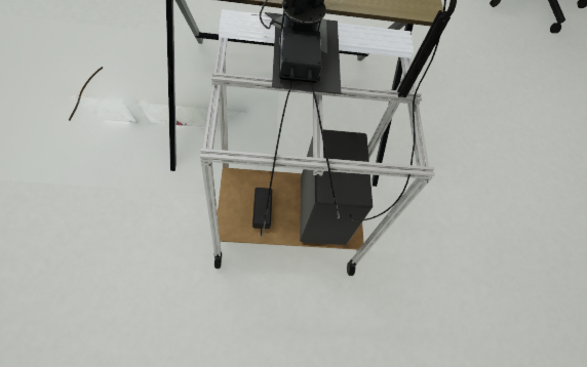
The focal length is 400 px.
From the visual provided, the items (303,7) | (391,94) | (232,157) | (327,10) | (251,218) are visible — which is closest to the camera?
(232,157)

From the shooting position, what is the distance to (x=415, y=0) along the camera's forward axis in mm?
1139

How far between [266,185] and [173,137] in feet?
1.371

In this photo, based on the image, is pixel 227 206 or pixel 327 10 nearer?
pixel 327 10

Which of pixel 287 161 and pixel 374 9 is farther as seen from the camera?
pixel 374 9

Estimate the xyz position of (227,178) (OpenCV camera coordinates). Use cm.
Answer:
(-23.2, -1.6, 141.4)

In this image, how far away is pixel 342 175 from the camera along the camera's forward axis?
3.688 feet

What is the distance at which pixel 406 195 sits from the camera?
3.174 ft

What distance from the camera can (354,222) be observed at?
1180 mm

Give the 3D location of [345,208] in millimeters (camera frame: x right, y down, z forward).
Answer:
(141, 68, 1095)

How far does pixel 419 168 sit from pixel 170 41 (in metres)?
0.976

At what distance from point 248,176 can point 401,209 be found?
0.598 m

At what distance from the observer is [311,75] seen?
0.894 metres

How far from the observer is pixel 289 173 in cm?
145.6

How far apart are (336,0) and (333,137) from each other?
0.371 m

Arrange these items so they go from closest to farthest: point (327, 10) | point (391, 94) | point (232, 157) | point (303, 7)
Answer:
1. point (232, 157)
2. point (303, 7)
3. point (391, 94)
4. point (327, 10)

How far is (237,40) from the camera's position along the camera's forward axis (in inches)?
71.85

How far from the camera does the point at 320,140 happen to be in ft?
2.954

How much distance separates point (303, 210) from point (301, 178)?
6.26 inches

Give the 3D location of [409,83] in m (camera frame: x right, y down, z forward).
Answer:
(0.268, -0.230, 0.933)

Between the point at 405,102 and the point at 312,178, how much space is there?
0.335 metres

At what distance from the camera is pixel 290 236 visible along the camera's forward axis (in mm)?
1341

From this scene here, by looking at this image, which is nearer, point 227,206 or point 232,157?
point 232,157
